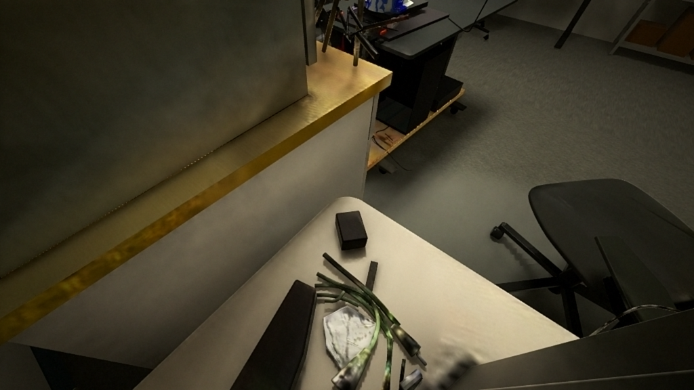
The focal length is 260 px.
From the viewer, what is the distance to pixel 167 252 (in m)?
0.34

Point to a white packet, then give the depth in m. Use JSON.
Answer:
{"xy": [350, 326], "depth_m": 0.377}

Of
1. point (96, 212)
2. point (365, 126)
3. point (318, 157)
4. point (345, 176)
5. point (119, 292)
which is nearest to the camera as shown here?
point (96, 212)

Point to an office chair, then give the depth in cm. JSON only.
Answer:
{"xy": [618, 229], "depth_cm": 85.6}

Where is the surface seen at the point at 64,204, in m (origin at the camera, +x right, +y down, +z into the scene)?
(-0.272, 0.009, 0.250)

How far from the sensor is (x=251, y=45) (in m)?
0.32

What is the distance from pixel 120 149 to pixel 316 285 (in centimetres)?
30.3

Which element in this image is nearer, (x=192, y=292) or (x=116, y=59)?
(x=116, y=59)

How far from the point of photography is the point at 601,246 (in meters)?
0.68

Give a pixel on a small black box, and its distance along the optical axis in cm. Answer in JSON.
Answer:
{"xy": [352, 235], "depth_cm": 44.3}

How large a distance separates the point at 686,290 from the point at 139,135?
4.306 ft

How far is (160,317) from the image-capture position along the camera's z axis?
0.39 m

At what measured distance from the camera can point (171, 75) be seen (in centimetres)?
27.0

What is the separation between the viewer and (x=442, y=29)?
44.42 inches

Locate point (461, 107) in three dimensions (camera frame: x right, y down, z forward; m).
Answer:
(0.856, -0.649, 1.941)

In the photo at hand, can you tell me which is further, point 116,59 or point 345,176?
point 345,176

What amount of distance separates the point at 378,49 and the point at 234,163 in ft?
5.53

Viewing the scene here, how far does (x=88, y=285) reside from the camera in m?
0.27

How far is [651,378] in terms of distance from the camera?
0.313ft

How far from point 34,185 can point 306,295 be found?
29.7cm
